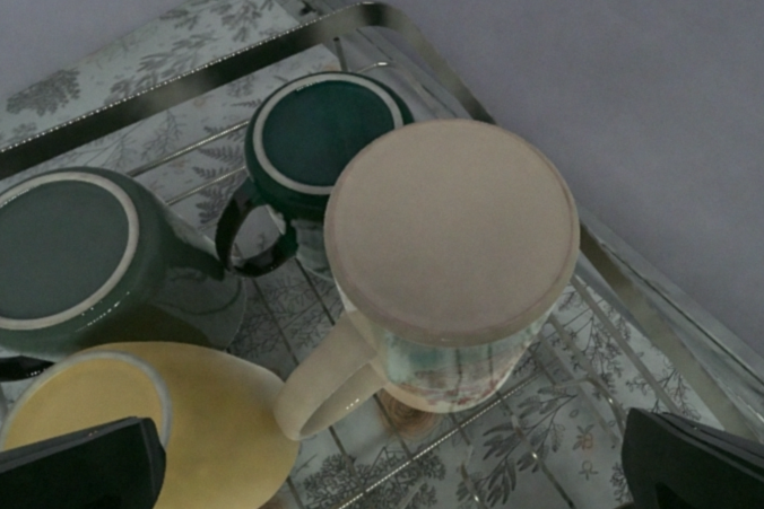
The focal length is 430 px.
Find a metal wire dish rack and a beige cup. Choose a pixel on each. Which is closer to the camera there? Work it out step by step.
Metal wire dish rack: at (203, 84), depth ~ 21.5 cm
Beige cup: at (428, 260), depth ~ 12.0 cm
Depths: 12.0 < 21.5
Answer: beige cup
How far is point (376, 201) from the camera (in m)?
0.126
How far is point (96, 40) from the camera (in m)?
0.355
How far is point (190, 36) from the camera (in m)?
0.367
